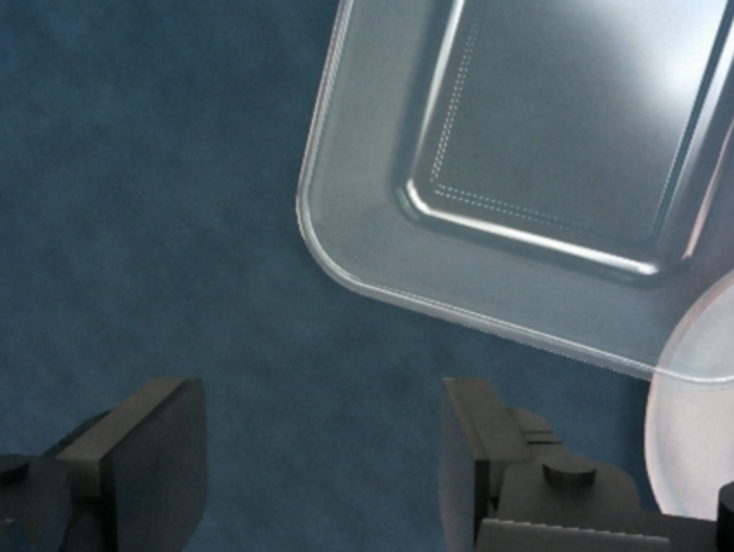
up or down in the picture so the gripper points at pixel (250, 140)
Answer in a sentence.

It has to go up to point at pixel (250, 140).

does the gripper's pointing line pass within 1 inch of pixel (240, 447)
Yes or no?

no

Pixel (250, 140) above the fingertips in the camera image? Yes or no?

Yes.

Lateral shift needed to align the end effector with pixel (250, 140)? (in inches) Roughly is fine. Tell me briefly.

Roughly 1 inch to the left.

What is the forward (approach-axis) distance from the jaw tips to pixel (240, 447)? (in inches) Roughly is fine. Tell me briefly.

5 inches or so.

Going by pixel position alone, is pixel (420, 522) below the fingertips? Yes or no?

Yes.

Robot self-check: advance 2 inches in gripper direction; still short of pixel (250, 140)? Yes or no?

yes

